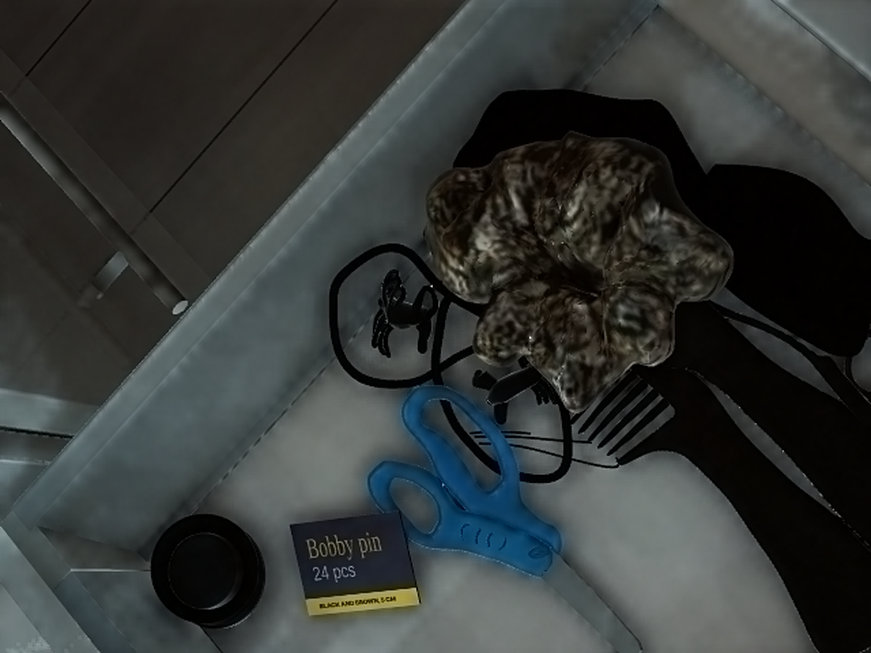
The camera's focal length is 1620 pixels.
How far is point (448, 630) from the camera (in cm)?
65.4
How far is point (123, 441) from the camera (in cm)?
64.6
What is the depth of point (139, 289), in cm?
90.1
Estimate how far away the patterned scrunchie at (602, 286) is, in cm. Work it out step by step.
Real span ≈ 9.6 cm
Edges: (510, 148), (642, 364)
Span in the image = √((642 - 510)² + (364 - 148)²) = 253 px
Distance = focal length · real span / span in the image = 1620 · 9.6 / 253 = 61.5 cm
